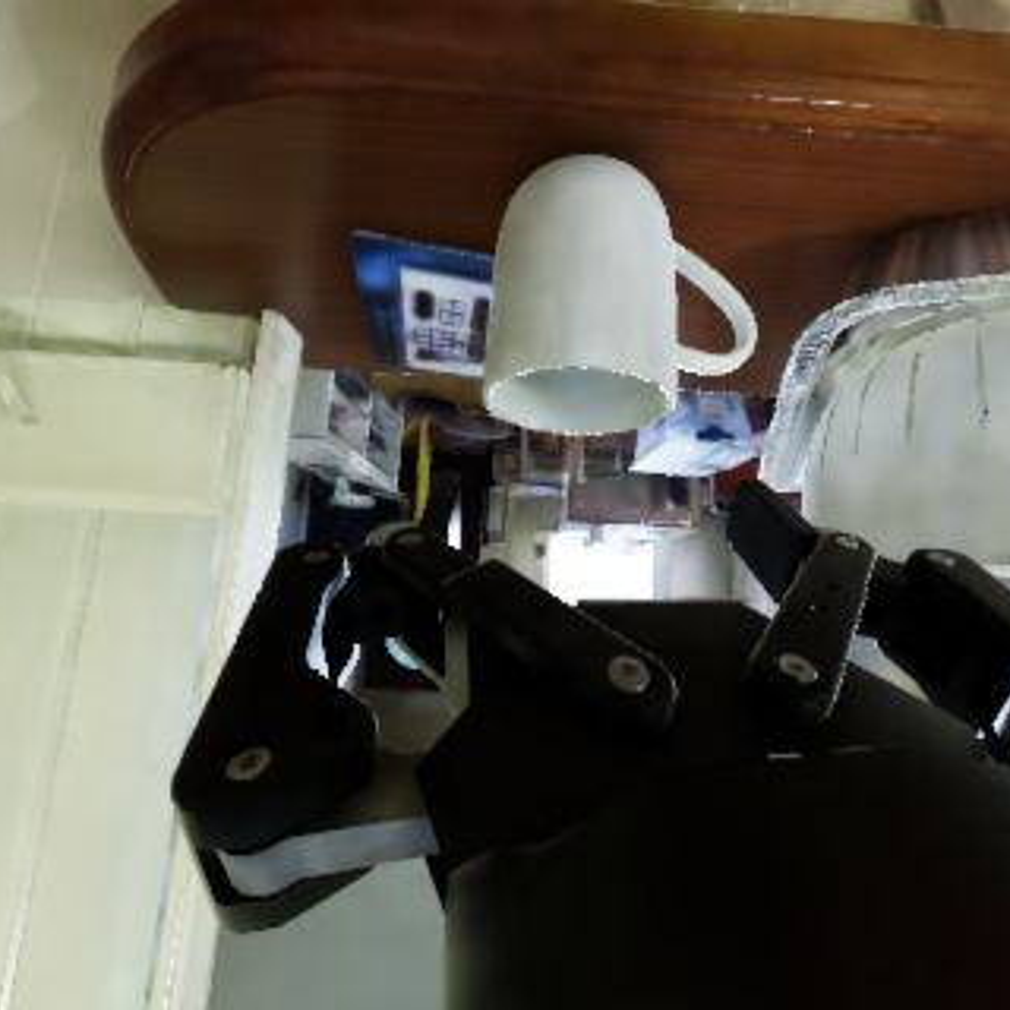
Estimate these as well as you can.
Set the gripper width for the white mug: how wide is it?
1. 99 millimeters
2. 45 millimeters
1.
